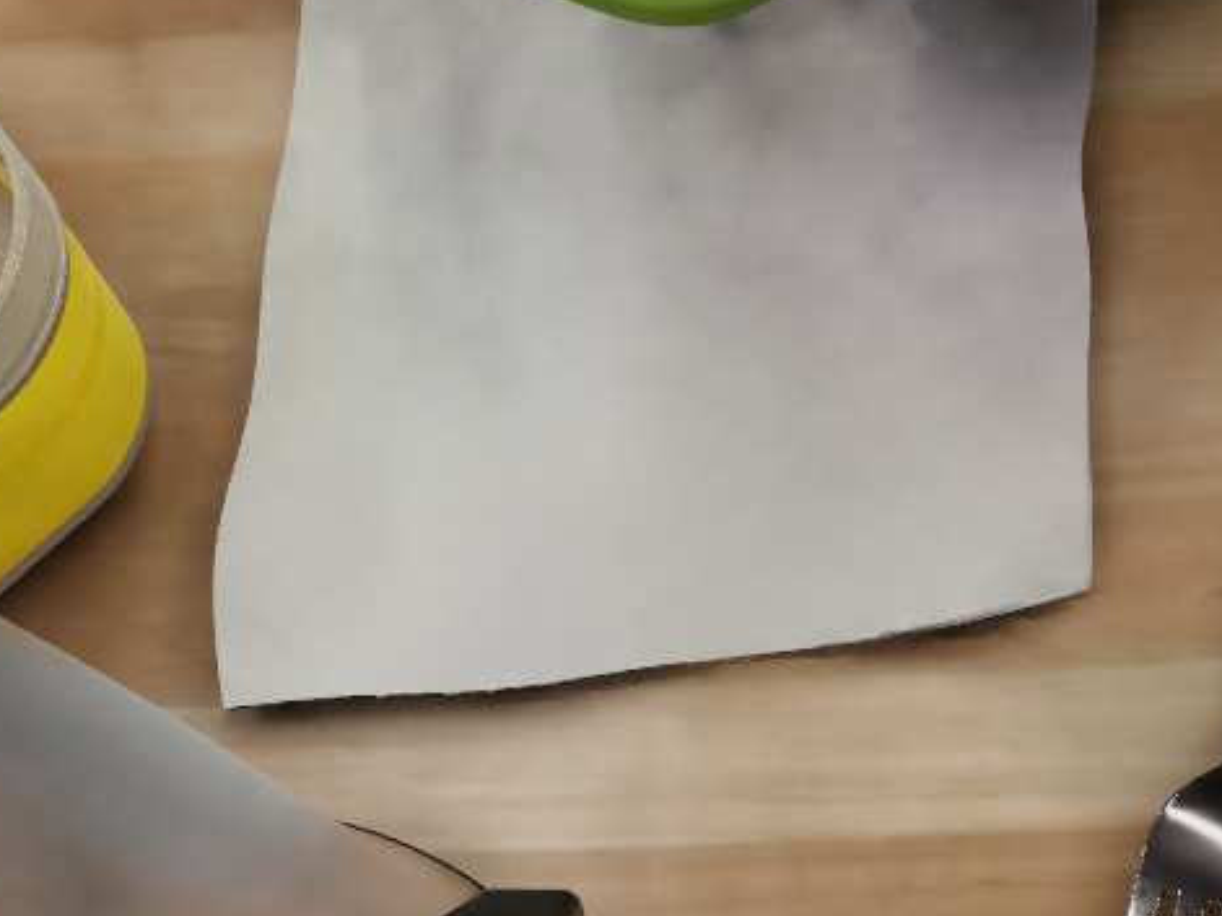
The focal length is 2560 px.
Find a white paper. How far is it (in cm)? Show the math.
Pixel: (701, 364)
Opposite edges: (262, 291), (1089, 299)
Apparent span = sqrt((1089 - 262)^2 + (299 - 291)^2) = 827 px
Real span: about 14.5 cm
Distance = focal length * real span / apparent span = 2560 * 14.5 / 827 = 44.9 cm
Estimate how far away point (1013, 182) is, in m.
0.44
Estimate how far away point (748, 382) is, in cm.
43.4
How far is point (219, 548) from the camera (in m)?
0.42
